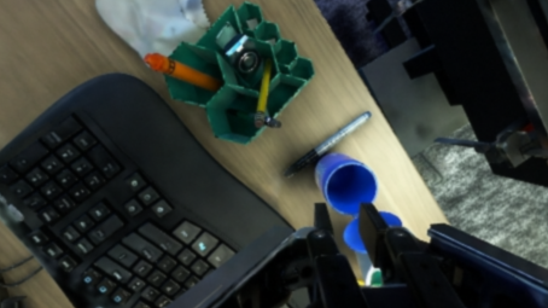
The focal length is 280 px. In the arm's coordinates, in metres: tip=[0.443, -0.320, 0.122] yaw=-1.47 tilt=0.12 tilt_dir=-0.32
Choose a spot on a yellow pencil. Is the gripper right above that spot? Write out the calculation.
Yellow pencil: at (267, 77)
Spot straight below the gripper: (310, 166)
Offset right in the image ≈ -0.051 m
Offset up in the image ≈ 0.103 m
Image right, in the arm's axes = (cos(yaw), sin(yaw)) = (cos(-1.47), sin(-1.47)) = (0.101, -0.995)
Image up, in the arm's axes = (-sin(yaw), cos(yaw)) = (0.995, 0.101)
Move = offset right × image right + offset up × image up = -0.051 × (0.101, -0.995) + 0.103 × (0.995, 0.101) = (0.097, 0.061) m
New position = tip + move = (0.443, -0.320) + (0.097, 0.061) = (0.540, -0.259) m
Distance to move = √(0.097² + 0.061²) = 0.115 m
Lined up (within 0.02 m)? 0.115 ≥ 0.02, so no
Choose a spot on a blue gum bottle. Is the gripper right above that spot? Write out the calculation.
Blue gum bottle: at (349, 181)
Spot straight below the gripper: (310, 166)
Offset right in the image ≈ 0.052 m
Offset up in the image ≈ -0.019 m
Image right, in the arm's axes = (cos(yaw), sin(yaw)) = (cos(-1.47), sin(-1.47)) = (0.101, -0.995)
Image up, in the arm's axes = (-sin(yaw), cos(yaw)) = (0.995, 0.101)
Move = offset right × image right + offset up × image up = 0.052 × (0.101, -0.995) + (-0.019) × (0.995, 0.101) = (-0.014, -0.054) m
New position = tip + move = (0.443, -0.320) + (-0.014, -0.054) = (0.429, -0.374) m
Distance to move = √((-0.014)² + (-0.054)²) = 0.056 m
Lined up (within 0.02 m)? 0.056 ≥ 0.02, so no
